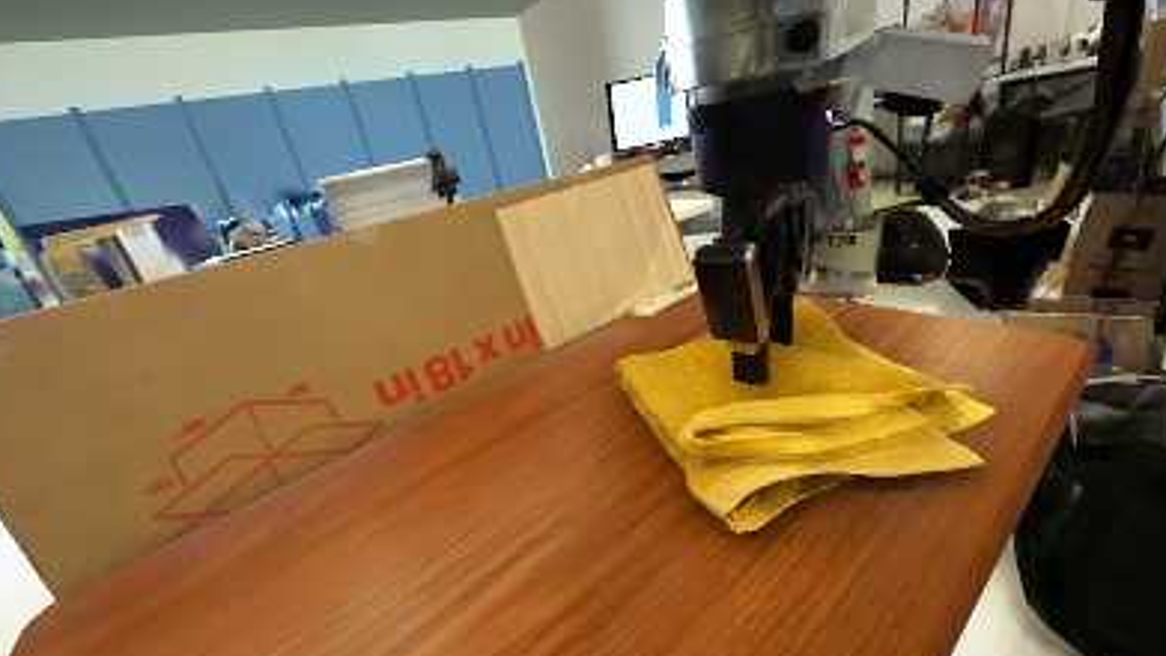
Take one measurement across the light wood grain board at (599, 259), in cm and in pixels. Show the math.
Physical span ≈ 14.8 cm
Edges: (573, 187), (620, 315)
Span in the image = √((620 − 573)² + (315 − 187)²) = 136 px
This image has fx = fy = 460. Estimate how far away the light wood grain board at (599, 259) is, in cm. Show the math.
Depth = focal length × physical span / span in the image = 460 × 14.8 / 136 = 50.1 cm
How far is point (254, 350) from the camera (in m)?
0.345
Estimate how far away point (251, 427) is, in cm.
34.4
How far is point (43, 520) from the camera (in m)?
0.288
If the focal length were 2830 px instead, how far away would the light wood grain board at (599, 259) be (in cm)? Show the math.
Depth = focal length × physical span / span in the image = 2830 × 14.8 / 136 = 308.0 cm
